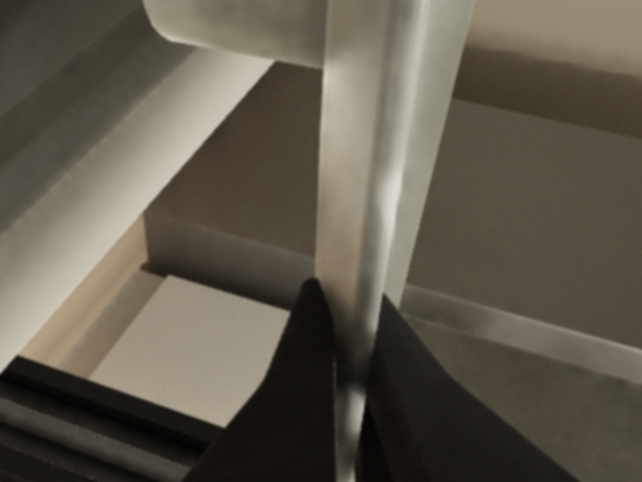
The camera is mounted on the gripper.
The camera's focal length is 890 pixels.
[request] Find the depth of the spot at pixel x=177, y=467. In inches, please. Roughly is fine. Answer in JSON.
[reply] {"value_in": 22}
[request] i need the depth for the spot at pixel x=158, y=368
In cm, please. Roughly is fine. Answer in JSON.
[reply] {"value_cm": 206}
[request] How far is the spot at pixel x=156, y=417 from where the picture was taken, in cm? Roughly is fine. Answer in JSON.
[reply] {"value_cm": 58}
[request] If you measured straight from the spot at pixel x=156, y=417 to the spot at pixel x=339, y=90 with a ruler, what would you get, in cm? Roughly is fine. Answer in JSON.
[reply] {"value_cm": 51}
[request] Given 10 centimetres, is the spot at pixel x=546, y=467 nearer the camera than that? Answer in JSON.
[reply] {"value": true}
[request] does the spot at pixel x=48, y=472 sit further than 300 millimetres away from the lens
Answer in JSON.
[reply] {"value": true}
